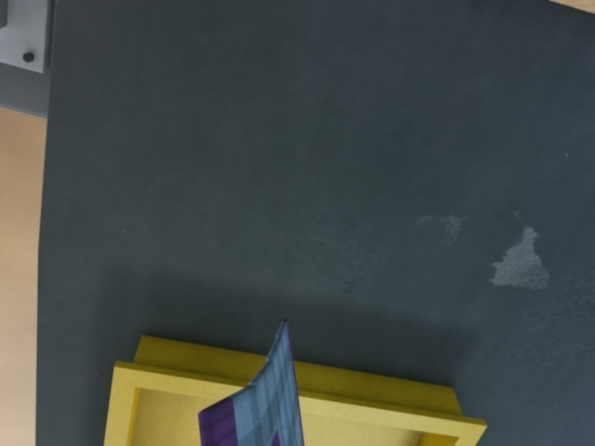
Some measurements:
Of the checkered cloth seen at x=233, y=423 and the point at x=193, y=233, which has the smaller depth? Use a full sentence. -> Comparing the checkered cloth seen at x=233, y=423 with the point at x=193, y=233, the nearer to the camera is the checkered cloth seen at x=233, y=423.
If I drew a straight line from the point at x=399, y=227 to the checkered cloth seen at x=233, y=423, how long would it be? Answer in millimetres. Use a full sentence. -> Measured point to point, the point at x=399, y=227 and the checkered cloth seen at x=233, y=423 are 332 millimeters apart.
For the point at x=18, y=17 and the point at x=325, y=3, which is farther from the camera? Use a full sentence. -> In terms of distance to the camera, between the point at x=18, y=17 and the point at x=325, y=3 the larger belongs to the point at x=18, y=17.
Say the depth of the point at x=390, y=237. Answer in millimetres. Use a full sentence. -> Measured from the camera, the point at x=390, y=237 is 524 millimeters away.
Camera-to-point at x=57, y=162 range? Answer in millimetres. Use a full sentence. -> The point at x=57, y=162 is at a depth of 474 millimeters.
Range to the point at x=537, y=115? Answer in millimetres. Use a full sentence. -> From where the picture was taken, the point at x=537, y=115 is about 467 millimeters away.
How long would a straight line from the point at x=390, y=237 to the point at x=57, y=162 be? Answer in millimetres. Use a full sentence. -> The point at x=57, y=162 lies at a distance from the point at x=390, y=237 of about 309 millimeters.
